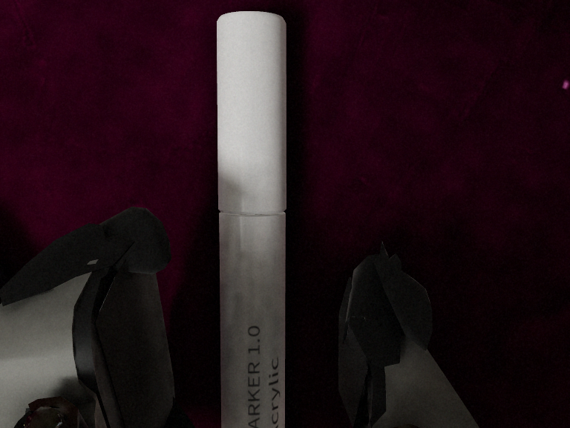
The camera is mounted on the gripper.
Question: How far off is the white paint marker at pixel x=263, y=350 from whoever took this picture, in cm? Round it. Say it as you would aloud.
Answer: thirteen centimetres

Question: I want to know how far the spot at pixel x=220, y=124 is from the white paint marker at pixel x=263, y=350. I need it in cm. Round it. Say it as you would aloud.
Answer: five centimetres

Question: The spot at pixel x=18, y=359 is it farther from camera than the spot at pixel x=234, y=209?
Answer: no

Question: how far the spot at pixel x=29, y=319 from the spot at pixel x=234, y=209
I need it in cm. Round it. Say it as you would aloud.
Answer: five centimetres

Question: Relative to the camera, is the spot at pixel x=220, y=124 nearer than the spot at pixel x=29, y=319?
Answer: no

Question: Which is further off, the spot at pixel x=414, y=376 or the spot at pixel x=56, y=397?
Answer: the spot at pixel x=414, y=376

